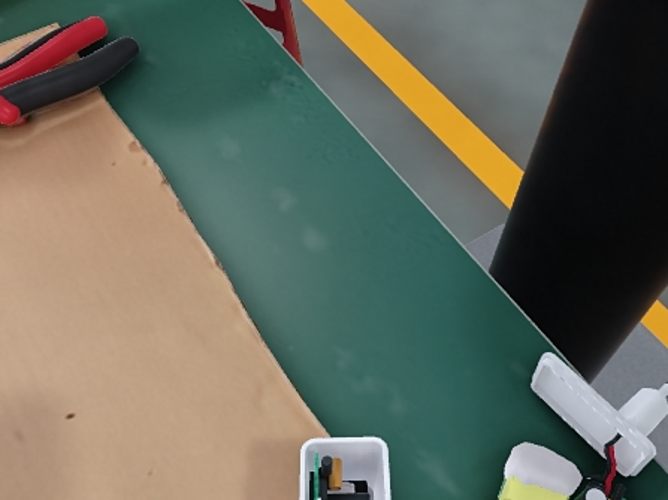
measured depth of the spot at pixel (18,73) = 39.8 cm
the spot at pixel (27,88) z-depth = 38.5 cm
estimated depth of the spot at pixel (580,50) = 36.3 cm
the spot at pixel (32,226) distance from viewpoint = 35.5 cm
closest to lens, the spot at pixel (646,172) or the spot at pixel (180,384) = The spot at pixel (180,384)
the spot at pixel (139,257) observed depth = 34.4 cm
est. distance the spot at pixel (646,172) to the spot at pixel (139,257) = 27.1 cm
